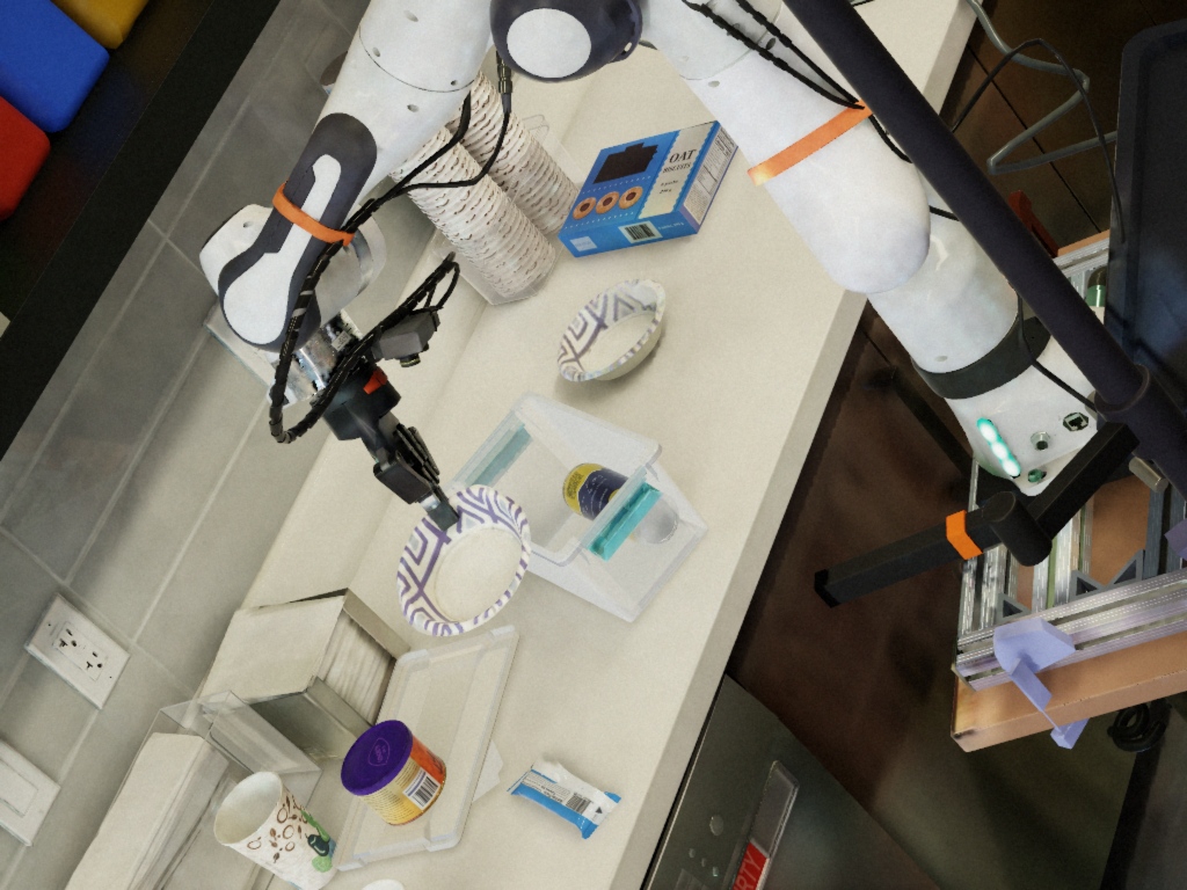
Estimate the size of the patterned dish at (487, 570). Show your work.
Physical span ≈ 15.2 cm
Opposite edges: (427, 634), (498, 491)
Span in pixels = √((498 − 427)² + (634 − 491)²) = 160 px
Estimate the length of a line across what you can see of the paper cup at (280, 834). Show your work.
Physical span ≈ 7.3 cm
Opposite edges: (251, 859), (308, 812)
Span in pixels = √((308 − 251)² + (859 − 812)²) = 74 px
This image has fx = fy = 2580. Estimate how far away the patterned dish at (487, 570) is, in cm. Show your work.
Distance = focal length × physical span ÷ span in pixels = 2580 × 15.2 ÷ 160 = 245.1 cm
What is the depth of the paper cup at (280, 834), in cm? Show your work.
Distance = focal length × physical span ÷ span in pixels = 2580 × 7.3 ÷ 74 = 254.5 cm
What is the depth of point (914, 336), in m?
2.322
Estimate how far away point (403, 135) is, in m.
2.206
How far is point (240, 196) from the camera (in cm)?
294.7
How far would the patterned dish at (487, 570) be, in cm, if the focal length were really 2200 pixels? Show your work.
Distance = focal length × physical span ÷ span in pixels = 2200 × 15.2 ÷ 160 = 209.0 cm
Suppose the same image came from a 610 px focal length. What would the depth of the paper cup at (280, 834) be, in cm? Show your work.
Distance = focal length × physical span ÷ span in pixels = 610 × 7.3 ÷ 74 = 60.2 cm
